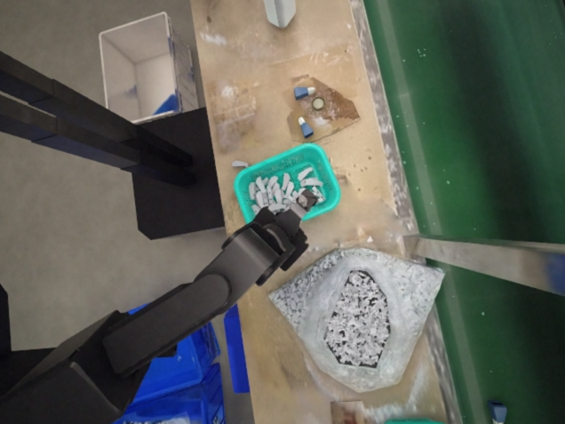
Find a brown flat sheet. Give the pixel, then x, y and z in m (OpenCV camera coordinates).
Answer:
[332,117], at (0.121, -0.227, 0.544)

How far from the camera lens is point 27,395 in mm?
211

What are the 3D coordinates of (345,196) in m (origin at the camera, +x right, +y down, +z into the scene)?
(0.147, -0.037, 0.529)

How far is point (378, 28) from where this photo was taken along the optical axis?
0.56m

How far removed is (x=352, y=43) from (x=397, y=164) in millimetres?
319

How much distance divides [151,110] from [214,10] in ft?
3.44

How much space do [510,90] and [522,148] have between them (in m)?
0.14

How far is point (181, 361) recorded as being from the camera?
1295 mm

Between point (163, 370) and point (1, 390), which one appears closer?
point (1, 390)

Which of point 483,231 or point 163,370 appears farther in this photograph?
point 163,370

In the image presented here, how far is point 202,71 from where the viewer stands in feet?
1.99

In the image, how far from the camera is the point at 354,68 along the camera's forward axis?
546mm

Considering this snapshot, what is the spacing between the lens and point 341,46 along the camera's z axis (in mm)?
555

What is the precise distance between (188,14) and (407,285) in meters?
1.94

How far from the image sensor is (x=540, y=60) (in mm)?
498

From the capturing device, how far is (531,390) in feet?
1.51

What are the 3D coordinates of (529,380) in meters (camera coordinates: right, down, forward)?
(0.507, 0.344, 0.461)

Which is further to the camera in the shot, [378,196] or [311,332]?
[378,196]
